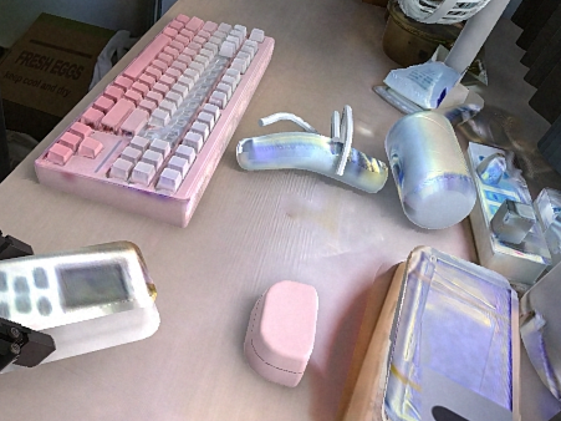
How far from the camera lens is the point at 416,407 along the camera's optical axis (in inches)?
13.66

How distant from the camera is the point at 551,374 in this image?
0.43 meters

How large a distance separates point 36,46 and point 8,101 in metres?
0.19

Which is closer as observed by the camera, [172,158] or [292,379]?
[292,379]

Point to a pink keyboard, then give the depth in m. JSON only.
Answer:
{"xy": [141, 120], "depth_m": 0.526}

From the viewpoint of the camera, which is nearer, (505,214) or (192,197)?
(192,197)

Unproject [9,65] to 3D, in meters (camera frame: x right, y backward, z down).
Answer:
(-0.780, -1.582, -0.417)

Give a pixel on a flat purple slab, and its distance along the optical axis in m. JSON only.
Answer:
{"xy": [474, 390], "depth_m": 0.367}

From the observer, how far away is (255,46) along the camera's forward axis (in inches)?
26.88

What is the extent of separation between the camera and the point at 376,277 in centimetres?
48.4

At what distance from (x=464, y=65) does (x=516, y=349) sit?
40.9cm

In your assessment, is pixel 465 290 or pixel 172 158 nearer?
pixel 465 290

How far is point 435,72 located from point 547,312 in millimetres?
358

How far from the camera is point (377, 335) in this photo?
42.4 centimetres

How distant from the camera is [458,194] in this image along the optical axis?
1.670 feet

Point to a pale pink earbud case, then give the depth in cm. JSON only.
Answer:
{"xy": [275, 324], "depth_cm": 38.7}

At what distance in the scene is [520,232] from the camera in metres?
0.51

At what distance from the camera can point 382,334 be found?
0.42 m

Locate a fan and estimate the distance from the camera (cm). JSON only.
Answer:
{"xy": [416, 94], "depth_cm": 69.3}

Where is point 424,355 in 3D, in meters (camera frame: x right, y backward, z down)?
(0.098, -0.380, 0.099)

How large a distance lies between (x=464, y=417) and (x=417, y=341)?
0.06 metres
